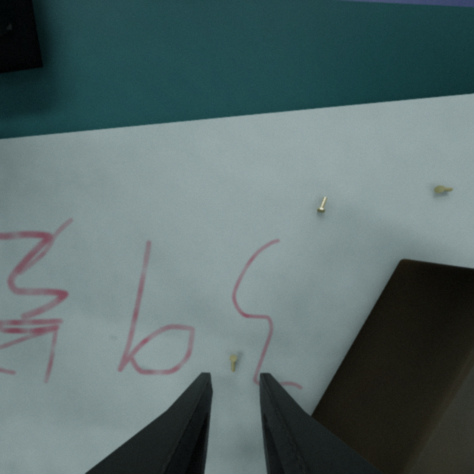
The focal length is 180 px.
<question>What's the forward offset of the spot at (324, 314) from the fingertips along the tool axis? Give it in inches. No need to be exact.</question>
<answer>1</answer>
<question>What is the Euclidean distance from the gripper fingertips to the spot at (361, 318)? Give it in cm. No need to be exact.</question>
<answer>8</answer>
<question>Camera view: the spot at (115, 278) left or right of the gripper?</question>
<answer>left</answer>
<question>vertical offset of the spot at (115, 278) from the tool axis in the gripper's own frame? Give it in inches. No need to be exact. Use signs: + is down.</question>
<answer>-2</answer>
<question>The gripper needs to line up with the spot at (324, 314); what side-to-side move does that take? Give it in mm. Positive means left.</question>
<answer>-54</answer>
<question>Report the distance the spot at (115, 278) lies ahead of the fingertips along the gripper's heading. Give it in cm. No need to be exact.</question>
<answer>2</answer>
